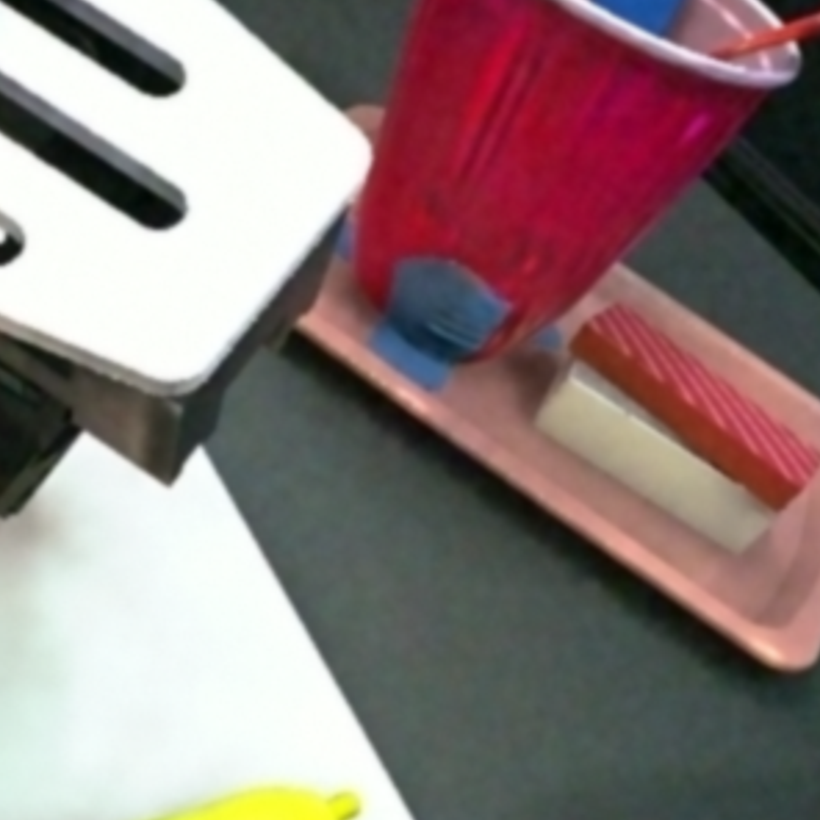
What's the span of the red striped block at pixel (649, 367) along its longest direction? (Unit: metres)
around 0.07 m
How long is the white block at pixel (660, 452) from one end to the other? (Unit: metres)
It's about 0.07 m long.
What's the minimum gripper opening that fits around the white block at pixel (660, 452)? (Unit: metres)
About 0.02 m.
